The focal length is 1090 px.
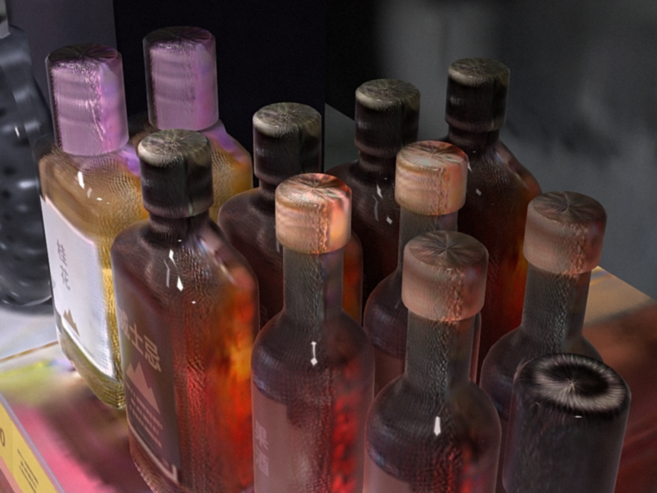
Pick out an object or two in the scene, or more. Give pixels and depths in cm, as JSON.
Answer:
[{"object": "dark round bottle", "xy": [561, 407], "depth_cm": 25.4}]

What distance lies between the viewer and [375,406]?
0.381 meters

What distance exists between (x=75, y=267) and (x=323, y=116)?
0.190 meters

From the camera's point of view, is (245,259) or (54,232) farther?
(54,232)

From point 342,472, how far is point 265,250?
95 millimetres

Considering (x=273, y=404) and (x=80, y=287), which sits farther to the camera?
(x=80, y=287)

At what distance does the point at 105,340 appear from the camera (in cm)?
52.4

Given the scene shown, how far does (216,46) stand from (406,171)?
0.213 metres

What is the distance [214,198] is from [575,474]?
0.954ft

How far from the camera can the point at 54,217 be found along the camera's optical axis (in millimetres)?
526

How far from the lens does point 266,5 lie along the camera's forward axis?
0.587 meters

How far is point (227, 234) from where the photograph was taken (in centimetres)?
47.3

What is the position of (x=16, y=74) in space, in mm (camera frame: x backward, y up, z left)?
(-567, 89, 162)

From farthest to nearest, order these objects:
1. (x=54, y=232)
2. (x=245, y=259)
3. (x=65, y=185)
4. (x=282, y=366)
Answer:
(x=54, y=232)
(x=65, y=185)
(x=245, y=259)
(x=282, y=366)

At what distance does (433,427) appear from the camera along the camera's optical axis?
1.194 feet

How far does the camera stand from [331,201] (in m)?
0.376

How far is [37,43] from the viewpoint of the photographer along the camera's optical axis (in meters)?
0.657

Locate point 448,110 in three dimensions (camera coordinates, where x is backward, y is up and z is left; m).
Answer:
(-0.500, 0.062, -0.055)
